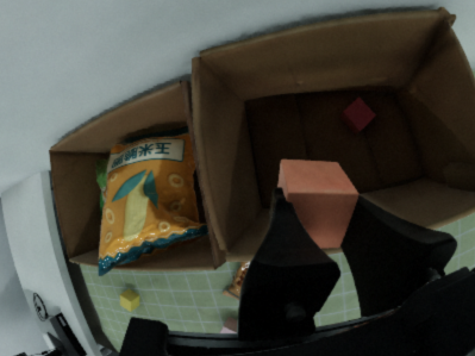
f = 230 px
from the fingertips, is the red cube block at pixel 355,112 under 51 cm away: yes
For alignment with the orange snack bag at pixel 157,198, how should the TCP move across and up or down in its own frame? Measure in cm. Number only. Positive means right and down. -13.6, 9.1
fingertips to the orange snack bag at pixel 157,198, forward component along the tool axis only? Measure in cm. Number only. 13.7
